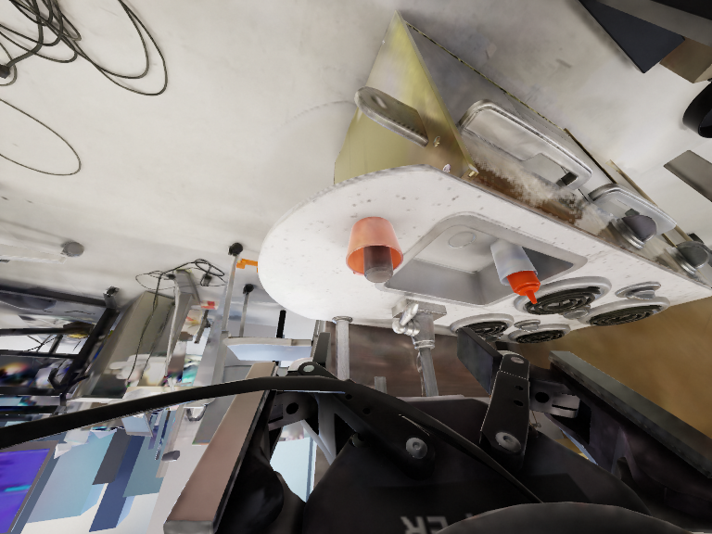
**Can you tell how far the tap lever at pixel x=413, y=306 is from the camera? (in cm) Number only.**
36.5

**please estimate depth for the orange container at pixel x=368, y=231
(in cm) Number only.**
21.7

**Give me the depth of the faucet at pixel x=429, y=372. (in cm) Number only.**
37.2

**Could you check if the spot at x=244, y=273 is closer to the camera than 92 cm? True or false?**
false

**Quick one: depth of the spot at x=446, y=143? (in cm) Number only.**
23.5

